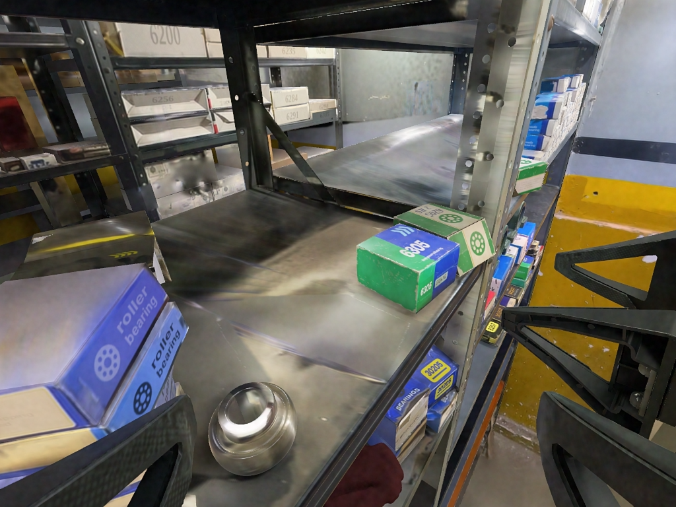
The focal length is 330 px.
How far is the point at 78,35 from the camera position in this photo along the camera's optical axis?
2.471 feet

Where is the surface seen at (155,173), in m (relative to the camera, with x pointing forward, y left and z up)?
(0.977, 0.536, 0.234)

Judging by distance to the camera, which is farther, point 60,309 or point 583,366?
point 583,366

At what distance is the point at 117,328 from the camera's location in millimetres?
133

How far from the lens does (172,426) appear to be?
8.4 centimetres

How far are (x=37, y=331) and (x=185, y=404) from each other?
0.076 m

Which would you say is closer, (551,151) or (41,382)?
(41,382)

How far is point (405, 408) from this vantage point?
1.279 ft

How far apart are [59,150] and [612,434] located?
1.048 m

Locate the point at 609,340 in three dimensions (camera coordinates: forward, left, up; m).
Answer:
(0.154, -0.126, -0.040)

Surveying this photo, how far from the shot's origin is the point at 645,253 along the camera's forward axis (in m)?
0.220

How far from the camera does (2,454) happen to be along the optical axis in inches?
4.46

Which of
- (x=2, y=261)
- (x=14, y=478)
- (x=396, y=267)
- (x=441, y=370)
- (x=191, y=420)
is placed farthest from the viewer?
(x=2, y=261)

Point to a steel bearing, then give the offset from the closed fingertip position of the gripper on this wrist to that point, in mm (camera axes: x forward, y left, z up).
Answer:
(259, 413), offset (106, 53, -51)

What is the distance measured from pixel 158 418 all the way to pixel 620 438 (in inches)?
3.90

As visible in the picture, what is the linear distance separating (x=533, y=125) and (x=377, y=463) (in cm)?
58.1

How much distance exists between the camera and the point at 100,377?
0.118m

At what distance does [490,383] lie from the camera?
102.3 cm
